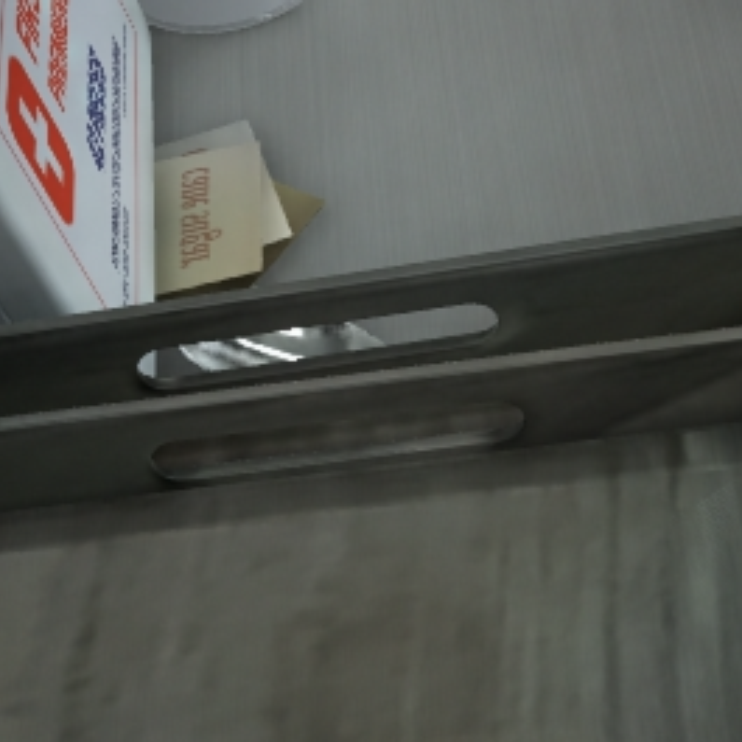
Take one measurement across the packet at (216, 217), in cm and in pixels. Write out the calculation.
Actual span ≈ 3.5 cm
Endpoints: (154, 219), (260, 216)
Apparent span = √((260 - 154)² + (219 - 216)²) = 106 px
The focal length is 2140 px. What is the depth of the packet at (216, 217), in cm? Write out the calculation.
Distance = focal length · actual span / apparent span = 2140 · 3.5 / 106 = 70.7 cm
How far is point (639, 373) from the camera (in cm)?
52.4
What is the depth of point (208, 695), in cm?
50.0
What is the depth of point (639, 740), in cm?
48.2
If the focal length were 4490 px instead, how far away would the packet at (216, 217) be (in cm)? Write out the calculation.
Distance = focal length · actual span / apparent span = 4490 · 3.5 / 106 = 148.3 cm
